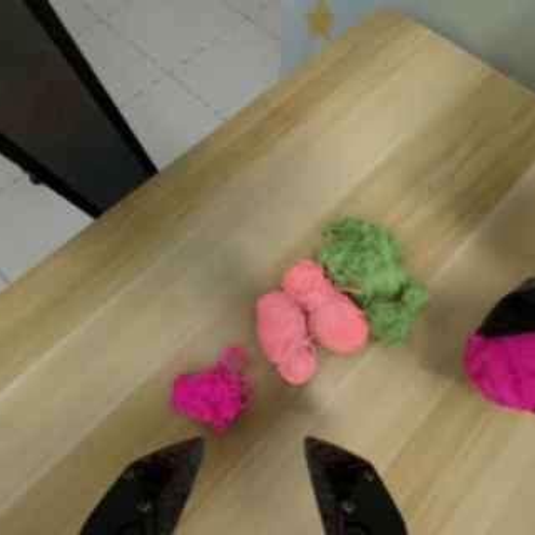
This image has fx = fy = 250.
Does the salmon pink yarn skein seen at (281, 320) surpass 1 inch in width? Yes
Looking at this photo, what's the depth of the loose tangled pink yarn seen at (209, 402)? 9.0 inches
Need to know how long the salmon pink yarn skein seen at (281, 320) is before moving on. 3.4 inches
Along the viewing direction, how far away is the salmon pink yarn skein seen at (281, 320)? 9.1 inches
